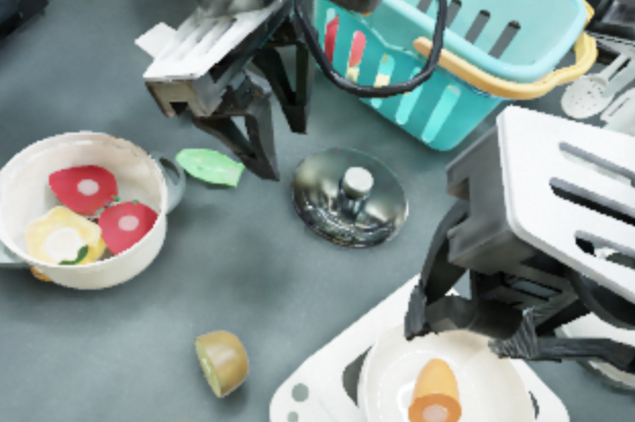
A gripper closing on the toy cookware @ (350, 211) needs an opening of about 113 mm.
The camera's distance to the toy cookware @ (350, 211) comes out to 390 mm.
